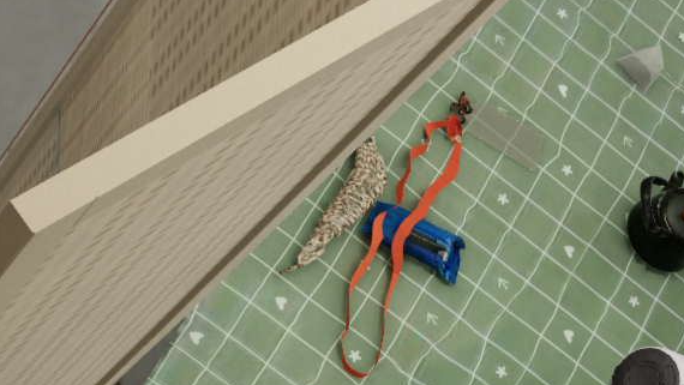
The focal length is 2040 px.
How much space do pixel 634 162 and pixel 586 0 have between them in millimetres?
218

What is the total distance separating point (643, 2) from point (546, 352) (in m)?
0.524

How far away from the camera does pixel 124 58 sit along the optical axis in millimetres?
2033

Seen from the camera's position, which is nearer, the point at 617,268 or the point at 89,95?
the point at 89,95

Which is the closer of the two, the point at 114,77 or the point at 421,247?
the point at 114,77

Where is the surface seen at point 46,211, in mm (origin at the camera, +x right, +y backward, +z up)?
(-136, -939, -9)

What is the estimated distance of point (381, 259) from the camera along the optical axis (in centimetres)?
220.7

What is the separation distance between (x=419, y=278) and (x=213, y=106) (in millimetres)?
1231

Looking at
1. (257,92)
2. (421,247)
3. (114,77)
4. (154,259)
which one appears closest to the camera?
(257,92)

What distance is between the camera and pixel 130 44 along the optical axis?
6.638 feet

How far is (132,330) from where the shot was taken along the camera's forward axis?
1.609m

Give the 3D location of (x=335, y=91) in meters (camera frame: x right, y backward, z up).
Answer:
(-0.004, -1.186, 0.059)

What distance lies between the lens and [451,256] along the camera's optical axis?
7.332 feet

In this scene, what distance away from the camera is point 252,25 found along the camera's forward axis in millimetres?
1689

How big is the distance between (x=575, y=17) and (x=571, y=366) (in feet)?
1.516

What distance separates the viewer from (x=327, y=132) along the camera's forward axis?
4.327 ft

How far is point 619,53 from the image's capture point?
2.487 metres
